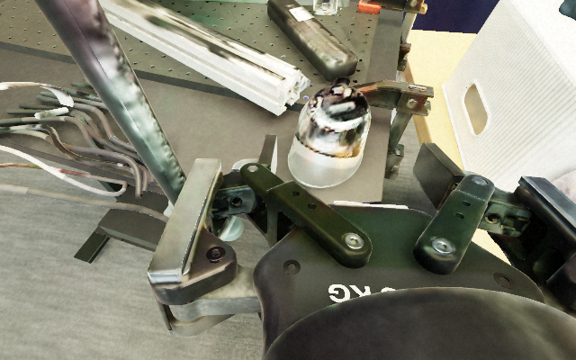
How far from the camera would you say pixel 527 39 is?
0.311m

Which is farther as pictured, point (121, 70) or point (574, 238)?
point (121, 70)

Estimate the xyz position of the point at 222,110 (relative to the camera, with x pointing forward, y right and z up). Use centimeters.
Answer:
(30.3, -7.7, 8.2)

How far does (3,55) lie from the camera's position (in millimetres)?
359

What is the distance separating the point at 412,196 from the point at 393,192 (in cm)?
8.8

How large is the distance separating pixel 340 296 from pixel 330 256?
13mm

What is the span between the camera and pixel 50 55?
13.76 inches

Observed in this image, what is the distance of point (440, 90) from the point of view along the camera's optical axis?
1.634ft

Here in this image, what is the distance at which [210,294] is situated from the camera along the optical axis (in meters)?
0.075

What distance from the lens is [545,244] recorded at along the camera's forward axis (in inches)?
3.73

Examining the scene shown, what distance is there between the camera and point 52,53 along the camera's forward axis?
1.134 feet

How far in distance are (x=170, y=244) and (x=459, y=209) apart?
0.095 m

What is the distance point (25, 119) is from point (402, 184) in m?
1.306

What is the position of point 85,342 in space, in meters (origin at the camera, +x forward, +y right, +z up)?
(0.867, -0.685, -0.548)

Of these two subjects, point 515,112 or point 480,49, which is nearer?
point 515,112

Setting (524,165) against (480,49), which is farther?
(480,49)

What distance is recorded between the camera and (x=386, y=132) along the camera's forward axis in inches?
11.30

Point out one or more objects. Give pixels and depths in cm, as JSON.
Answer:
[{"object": "thin white cable", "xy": [55, 171], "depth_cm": 21.1}, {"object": "shiny metallic cup", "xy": [344, 129], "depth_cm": 20.5}, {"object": "long black box", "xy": [337, 58], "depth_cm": 29.8}]
